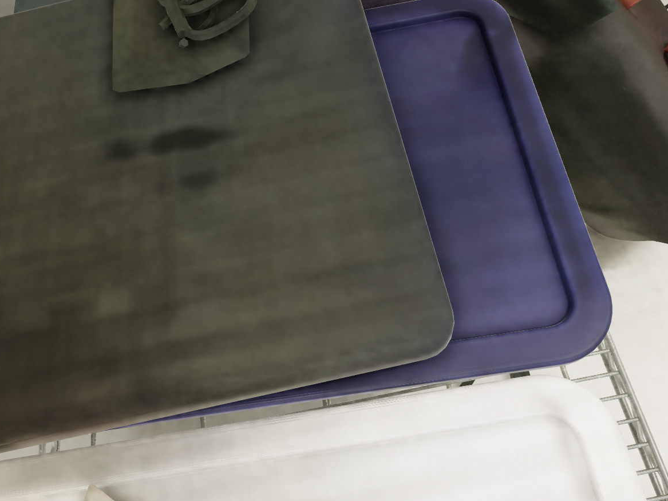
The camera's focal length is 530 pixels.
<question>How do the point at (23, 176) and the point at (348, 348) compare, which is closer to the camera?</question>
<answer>The point at (348, 348)</answer>
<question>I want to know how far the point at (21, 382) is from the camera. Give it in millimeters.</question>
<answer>About 290 mm</answer>
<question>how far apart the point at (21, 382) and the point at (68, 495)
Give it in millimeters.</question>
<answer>About 70 mm</answer>
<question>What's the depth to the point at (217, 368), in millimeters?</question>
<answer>About 279 mm</answer>
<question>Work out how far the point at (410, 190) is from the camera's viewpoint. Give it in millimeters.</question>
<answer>About 311 mm</answer>
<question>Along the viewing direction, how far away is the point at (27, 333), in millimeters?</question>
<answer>About 303 mm</answer>
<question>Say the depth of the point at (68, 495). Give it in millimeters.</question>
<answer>About 300 mm</answer>
